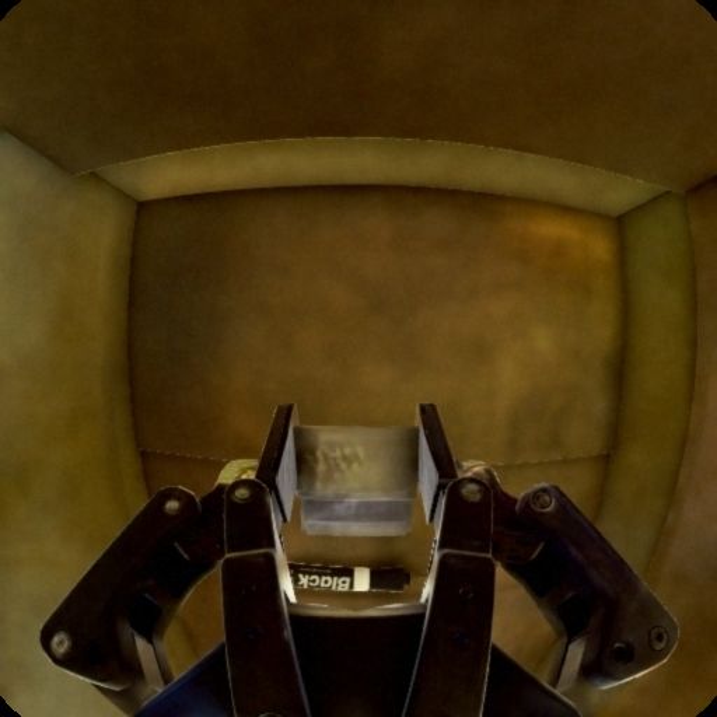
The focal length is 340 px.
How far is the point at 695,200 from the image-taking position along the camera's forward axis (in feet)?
0.340

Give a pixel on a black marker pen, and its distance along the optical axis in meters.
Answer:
[362,583], 0.187 meters

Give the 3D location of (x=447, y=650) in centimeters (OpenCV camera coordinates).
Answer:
(1.5, 4.8, 4.0)

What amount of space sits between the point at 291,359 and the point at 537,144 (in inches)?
6.64

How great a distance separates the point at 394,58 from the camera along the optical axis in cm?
7.3

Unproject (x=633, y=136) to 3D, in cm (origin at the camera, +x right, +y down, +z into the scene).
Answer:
(11.1, -9.0, 8.4)

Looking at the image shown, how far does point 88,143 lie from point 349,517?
0.199 m

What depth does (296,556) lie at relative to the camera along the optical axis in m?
0.207

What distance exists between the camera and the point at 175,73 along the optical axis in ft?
0.234

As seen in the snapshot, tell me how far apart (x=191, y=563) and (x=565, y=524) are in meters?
0.100

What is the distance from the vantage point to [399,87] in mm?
87

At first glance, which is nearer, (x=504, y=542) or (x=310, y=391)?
(x=504, y=542)

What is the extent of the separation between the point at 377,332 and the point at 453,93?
13.3 centimetres

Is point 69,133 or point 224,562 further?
point 69,133

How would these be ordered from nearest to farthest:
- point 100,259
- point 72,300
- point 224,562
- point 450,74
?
1. point 224,562
2. point 450,74
3. point 72,300
4. point 100,259

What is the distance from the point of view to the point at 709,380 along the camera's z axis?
0.104 m

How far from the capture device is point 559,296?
19.3 cm

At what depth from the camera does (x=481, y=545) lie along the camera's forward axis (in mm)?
62
